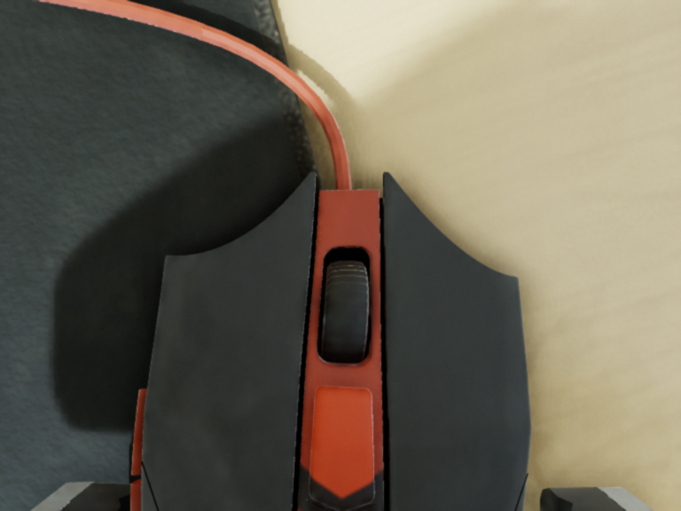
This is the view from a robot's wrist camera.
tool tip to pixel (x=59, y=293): 7.8 cm
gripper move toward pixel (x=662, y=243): right by 7.4 cm / up by 5.6 cm / forward by 1.1 cm
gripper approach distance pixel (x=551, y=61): 1.0 cm
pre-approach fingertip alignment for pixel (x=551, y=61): right by 4.9 cm / up by 9.8 cm
